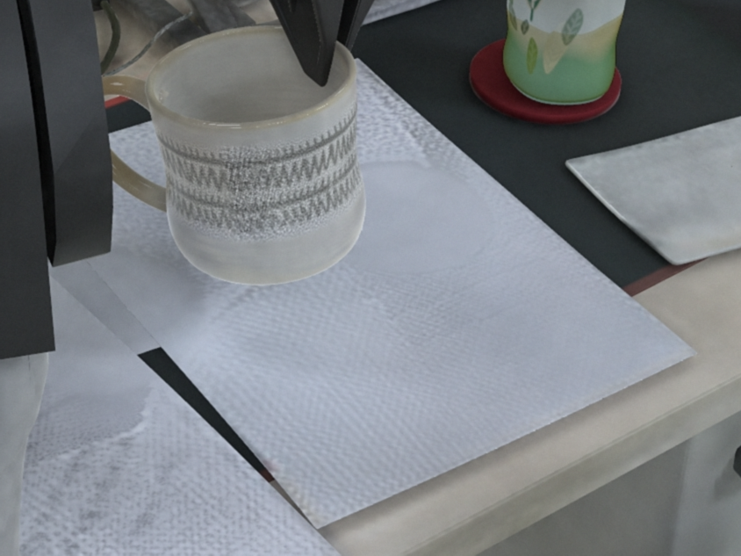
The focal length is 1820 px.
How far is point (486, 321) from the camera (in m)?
0.859
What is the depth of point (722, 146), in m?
0.991
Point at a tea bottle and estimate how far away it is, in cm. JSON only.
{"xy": [578, 11], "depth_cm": 96.5}
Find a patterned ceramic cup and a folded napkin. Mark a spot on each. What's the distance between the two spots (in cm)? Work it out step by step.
Patterned ceramic cup: pixel (248, 126), depth ≈ 74.5 cm
Folded napkin: pixel (722, 194), depth ≈ 95.4 cm
Offset in the image plane ≈ 22.6 cm
Depth offset = 95.4 - 74.5 = 20.9 cm
Total distance = √(offset in the image plane² + depth offset²) = √(22.6² + 20.9²) = 30.8 cm
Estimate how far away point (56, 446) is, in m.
0.773
